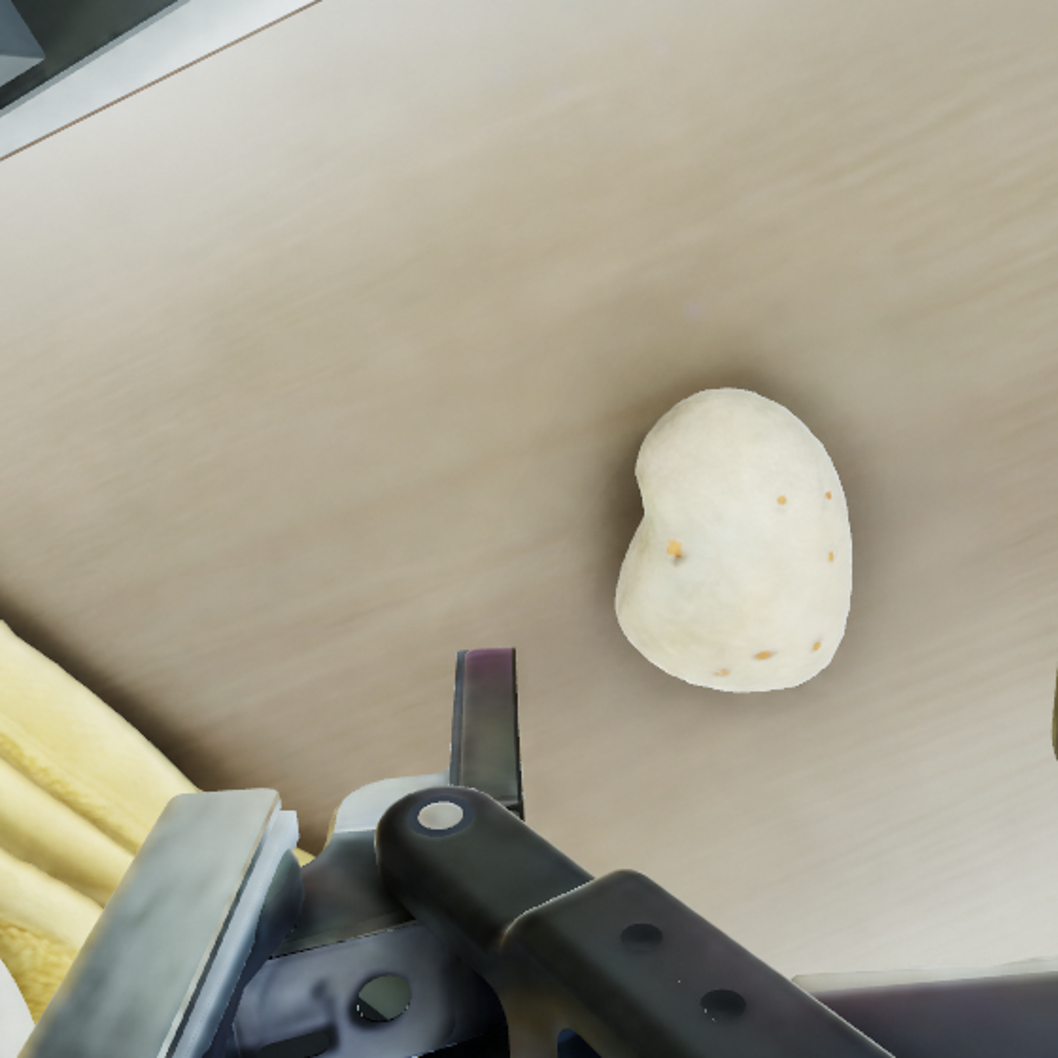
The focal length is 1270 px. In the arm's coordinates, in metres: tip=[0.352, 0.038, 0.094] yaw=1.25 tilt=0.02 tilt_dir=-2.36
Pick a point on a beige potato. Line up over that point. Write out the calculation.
Beige potato: pixel (705, 567)
Going straight down, the gripper lands at: (731, 569)
Offset right in the image ≈ -0.004 m
Offset up in the image ≈ 0.001 m
Image right, in the arm's axes = (cos(yaw), sin(yaw)) = (cos(1.25), sin(1.25)) = (0.315, 0.949)
Image up, in the arm's axes = (-sin(yaw), cos(yaw)) = (-0.949, 0.315)
Move = offset right * image right + offset up * image up = -0.004 * (0.315, 0.949) + 0.001 * (-0.949, 0.315) = (-0.002, -0.003) m
New position = tip + move = (0.352, 0.038) + (-0.002, -0.003) = (0.350, 0.035) m
Length of the move = sqrt((-0.002)^2 + (-0.003)^2) = 0.004 m
Lined up before the move (within 0.02 m)? 0.004 < 0.02, so yes
